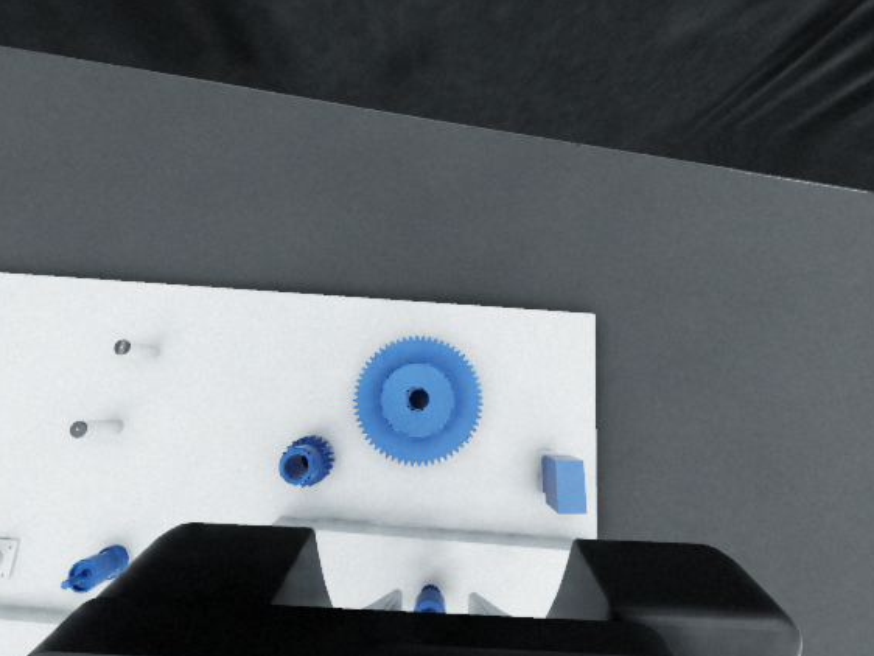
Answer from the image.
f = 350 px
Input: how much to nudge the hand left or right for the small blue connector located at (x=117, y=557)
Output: left 14.8 centimetres
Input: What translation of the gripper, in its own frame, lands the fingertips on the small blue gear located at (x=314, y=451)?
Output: left 5.6 centimetres / up 4.3 centimetres / forward 3.5 centimetres
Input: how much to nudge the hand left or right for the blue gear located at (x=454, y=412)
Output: right 0.8 centimetres
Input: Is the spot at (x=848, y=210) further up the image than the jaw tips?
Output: yes
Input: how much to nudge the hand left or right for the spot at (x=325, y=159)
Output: left 6.9 centimetres
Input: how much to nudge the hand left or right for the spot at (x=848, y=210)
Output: right 23.9 centimetres
